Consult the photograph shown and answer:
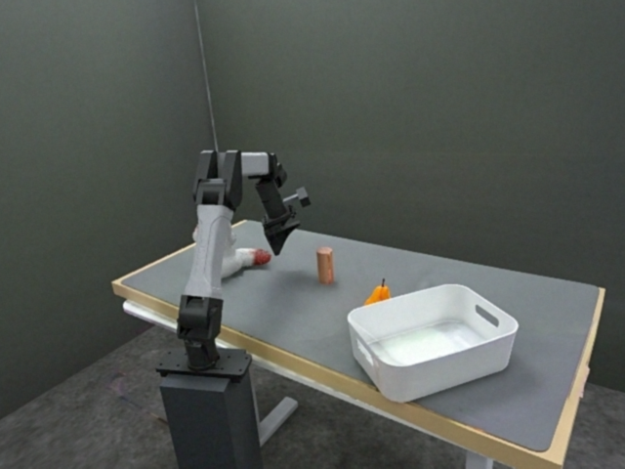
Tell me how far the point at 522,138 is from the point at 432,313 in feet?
3.447

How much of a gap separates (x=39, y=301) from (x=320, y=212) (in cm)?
141.2

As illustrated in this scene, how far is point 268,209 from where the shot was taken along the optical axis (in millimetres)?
1250

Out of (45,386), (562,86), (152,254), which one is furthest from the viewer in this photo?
(152,254)

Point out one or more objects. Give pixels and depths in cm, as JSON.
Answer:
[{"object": "brown wooden cylinder", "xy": [325, 262], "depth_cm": 124.8}, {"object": "white plastic basket", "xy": [450, 335], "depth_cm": 100.9}]

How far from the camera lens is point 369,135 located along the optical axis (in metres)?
2.120

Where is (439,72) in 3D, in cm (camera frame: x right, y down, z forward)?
(51.1, -65.0, 185.3)

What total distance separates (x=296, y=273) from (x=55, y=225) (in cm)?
131.7

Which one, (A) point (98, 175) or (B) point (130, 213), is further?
(B) point (130, 213)

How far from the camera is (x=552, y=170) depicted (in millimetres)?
1751

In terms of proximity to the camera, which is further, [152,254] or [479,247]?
[152,254]

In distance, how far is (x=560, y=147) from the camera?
5.610 ft

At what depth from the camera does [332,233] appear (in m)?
2.436

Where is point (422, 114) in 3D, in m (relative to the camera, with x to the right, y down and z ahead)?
(0.464, -0.508, 1.951)

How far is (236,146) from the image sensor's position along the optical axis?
2.609 m

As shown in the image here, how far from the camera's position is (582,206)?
5.699 ft

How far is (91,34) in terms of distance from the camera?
2039 millimetres

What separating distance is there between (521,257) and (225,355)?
1.430 meters
